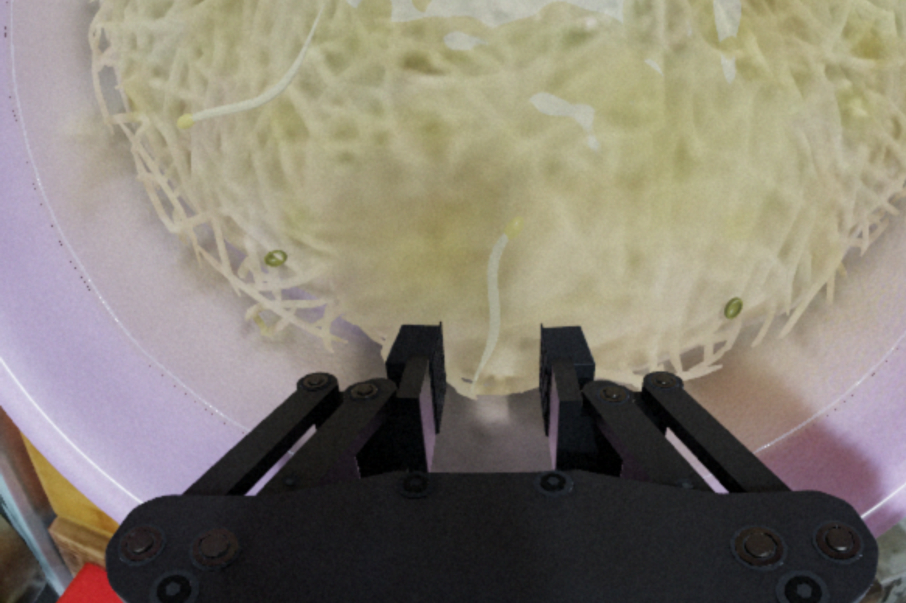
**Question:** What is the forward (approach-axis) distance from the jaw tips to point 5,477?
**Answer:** The approach-axis offset between the TCP and point 5,477 is 44 mm.

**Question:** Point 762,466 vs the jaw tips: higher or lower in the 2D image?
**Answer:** Point 762,466 is lower in the 2D image.

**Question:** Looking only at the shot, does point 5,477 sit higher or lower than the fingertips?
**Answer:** In the shot, point 5,477 appears lower than the fingertips.

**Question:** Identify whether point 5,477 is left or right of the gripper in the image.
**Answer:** Compared with the jaws, point 5,477 is off to the left.

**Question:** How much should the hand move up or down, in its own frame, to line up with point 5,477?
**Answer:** The gripper's vertical error to point 5,477, expressed in its own frame, is 147 mm down.

